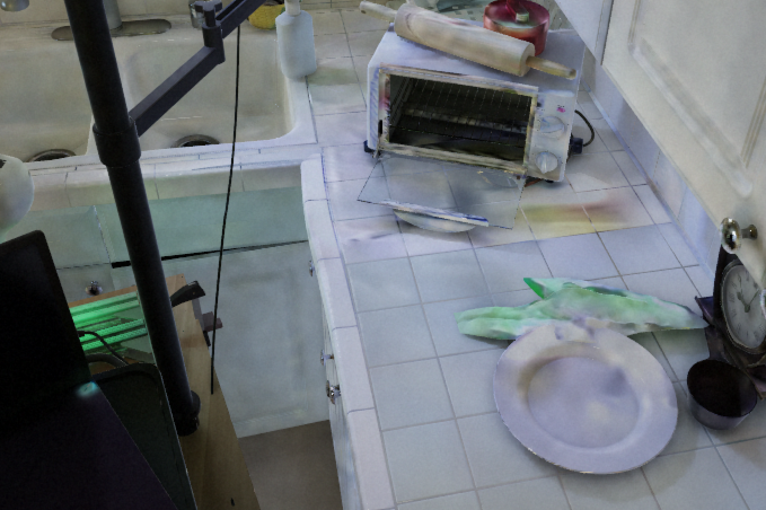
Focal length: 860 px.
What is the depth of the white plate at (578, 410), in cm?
120.3
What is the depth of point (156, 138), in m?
2.02
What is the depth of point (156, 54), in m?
1.98
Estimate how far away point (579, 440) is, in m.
1.16
